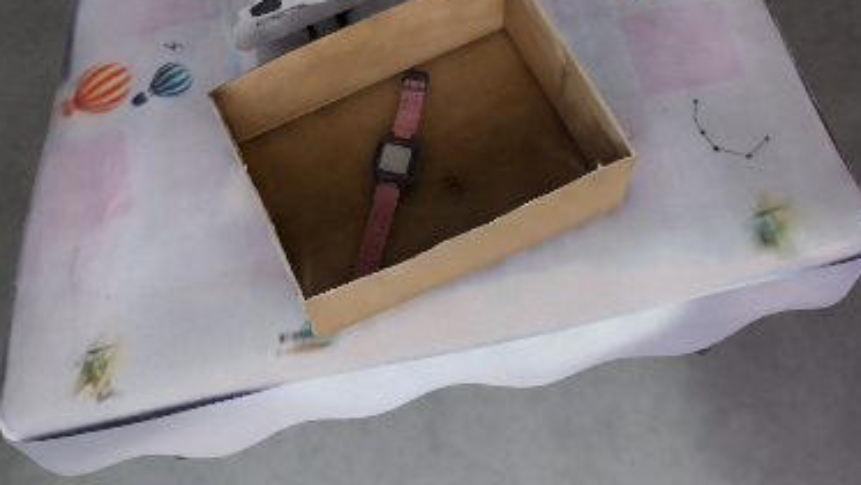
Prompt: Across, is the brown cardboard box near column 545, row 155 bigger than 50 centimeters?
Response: No.

